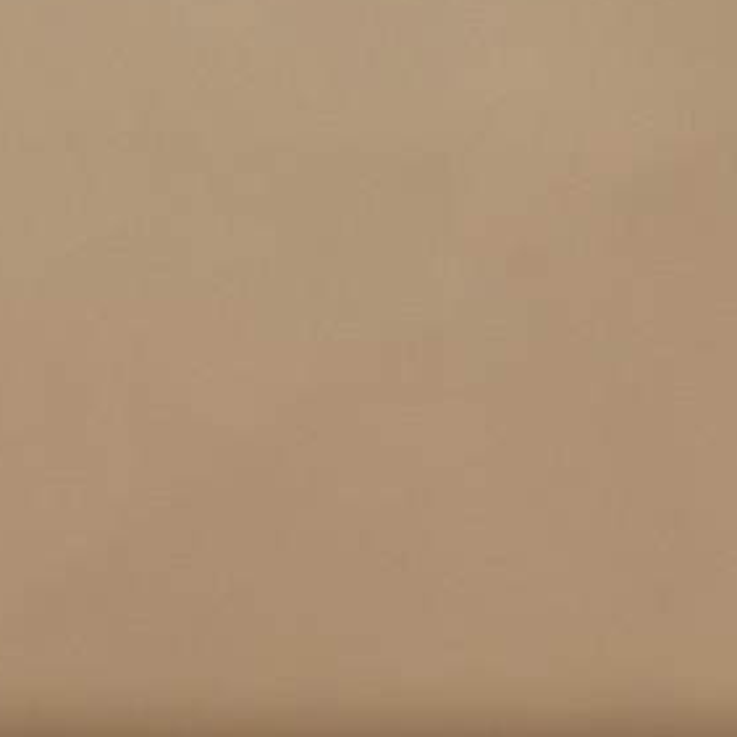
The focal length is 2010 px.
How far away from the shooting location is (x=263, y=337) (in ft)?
0.775

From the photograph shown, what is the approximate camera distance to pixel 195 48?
0.234m

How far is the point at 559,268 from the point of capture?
239mm

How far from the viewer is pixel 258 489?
0.237 metres

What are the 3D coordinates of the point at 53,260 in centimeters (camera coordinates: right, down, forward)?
(-3.6, -1.2, 23.4)

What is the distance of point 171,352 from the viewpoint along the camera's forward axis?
0.235m

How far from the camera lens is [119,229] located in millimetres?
234

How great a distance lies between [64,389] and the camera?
234 millimetres

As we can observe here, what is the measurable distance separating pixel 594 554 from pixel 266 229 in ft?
0.180

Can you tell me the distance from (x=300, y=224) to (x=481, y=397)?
0.030 m

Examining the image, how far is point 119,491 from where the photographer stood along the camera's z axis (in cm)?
23.5

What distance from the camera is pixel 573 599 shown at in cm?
24.1

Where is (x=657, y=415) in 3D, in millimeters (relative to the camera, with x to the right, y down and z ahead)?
(34, 6, 241)

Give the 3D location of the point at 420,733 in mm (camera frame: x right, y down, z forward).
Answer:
(6, 44, 240)
